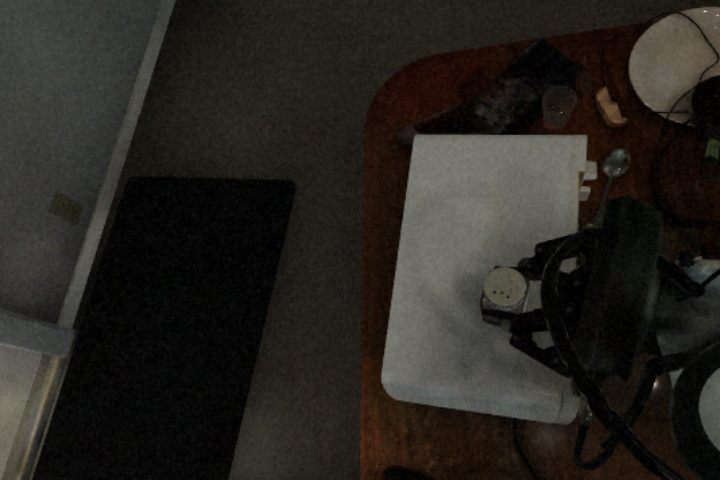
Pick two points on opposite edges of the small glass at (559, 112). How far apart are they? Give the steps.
Actual size ≈ 6.9 cm
Endpoints: (559, 85), (559, 128)
Apparent size = 128 - 85 = 43 px
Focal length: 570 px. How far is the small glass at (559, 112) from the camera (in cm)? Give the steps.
Depth = focal length · actual size / apparent size = 570 · 6.9 / 43 = 91.5 cm
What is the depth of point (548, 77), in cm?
98.1
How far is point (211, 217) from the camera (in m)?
2.04
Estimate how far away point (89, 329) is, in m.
2.02
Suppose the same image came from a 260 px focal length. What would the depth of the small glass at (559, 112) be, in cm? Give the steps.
Depth = focal length · actual size / apparent size = 260 · 6.9 / 43 = 41.7 cm
